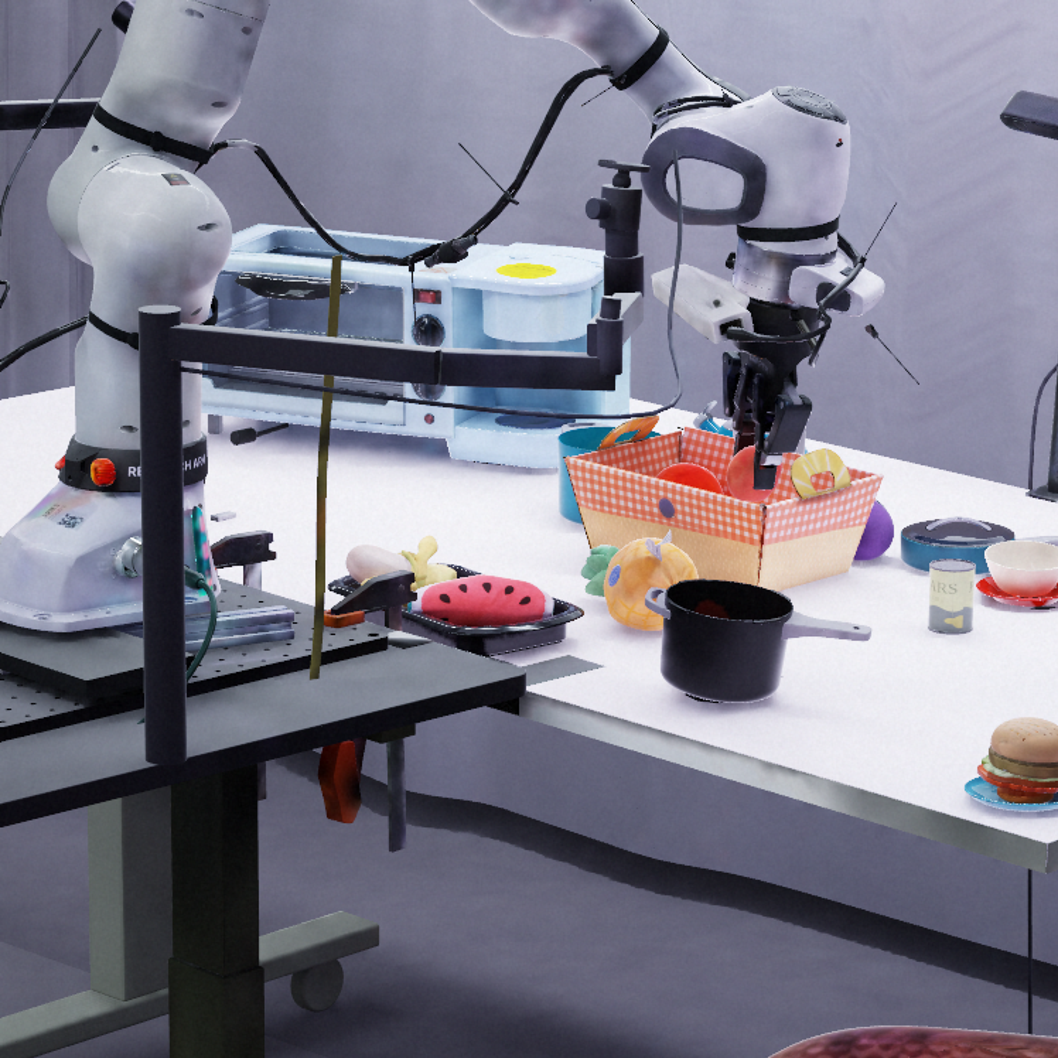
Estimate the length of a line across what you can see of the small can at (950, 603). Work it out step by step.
Physical size ≈ 7.3 cm
Edges: (950, 634), (952, 558)
Apparent size = √((952 - 950)² + (634 - 558)²) = 76 px
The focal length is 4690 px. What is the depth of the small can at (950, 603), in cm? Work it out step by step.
Depth = focal length × physical size / apparent size = 4690 × 7.3 / 76 = 450.5 cm
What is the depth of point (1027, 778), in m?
3.844
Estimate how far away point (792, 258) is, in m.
4.084
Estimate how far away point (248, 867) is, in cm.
424.4
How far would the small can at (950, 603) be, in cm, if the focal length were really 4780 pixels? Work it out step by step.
Depth = focal length × physical size / apparent size = 4780 × 7.3 / 76 = 459.1 cm
